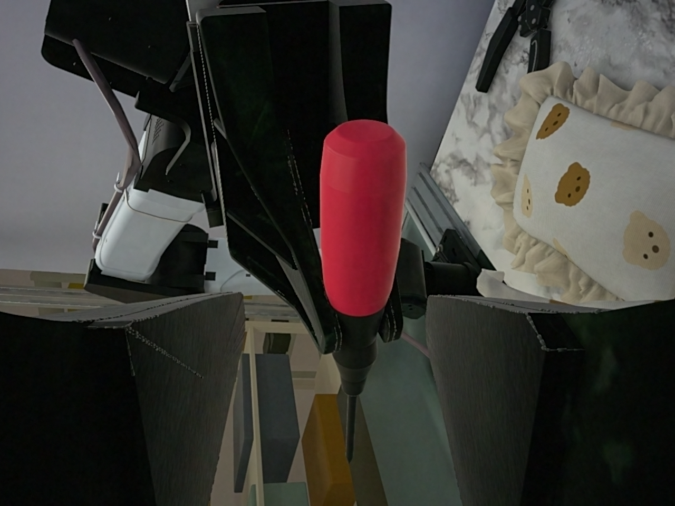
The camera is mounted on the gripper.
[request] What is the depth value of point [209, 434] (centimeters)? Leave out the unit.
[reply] 8.8
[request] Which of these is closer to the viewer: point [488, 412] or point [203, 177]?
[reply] point [488, 412]
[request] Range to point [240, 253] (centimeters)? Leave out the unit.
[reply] 21.6
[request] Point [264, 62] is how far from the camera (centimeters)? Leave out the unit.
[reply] 16.8
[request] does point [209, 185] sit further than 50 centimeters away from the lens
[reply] no
